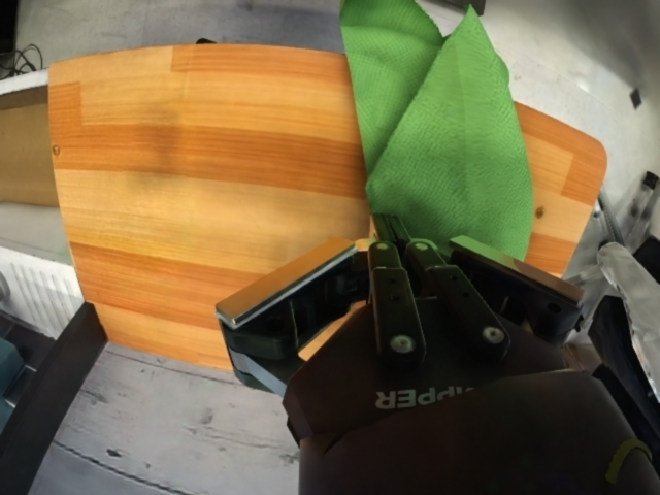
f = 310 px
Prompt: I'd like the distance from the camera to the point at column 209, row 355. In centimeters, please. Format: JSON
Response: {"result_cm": 24.0}

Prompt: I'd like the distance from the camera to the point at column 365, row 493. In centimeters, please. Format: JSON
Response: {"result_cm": 3.4}

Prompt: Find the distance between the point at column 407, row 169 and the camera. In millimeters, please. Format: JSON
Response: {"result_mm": 142}

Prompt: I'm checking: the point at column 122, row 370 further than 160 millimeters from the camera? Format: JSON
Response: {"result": true}

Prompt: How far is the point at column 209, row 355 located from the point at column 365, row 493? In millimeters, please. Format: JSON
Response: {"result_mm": 239}

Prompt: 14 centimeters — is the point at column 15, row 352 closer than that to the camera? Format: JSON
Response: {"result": false}

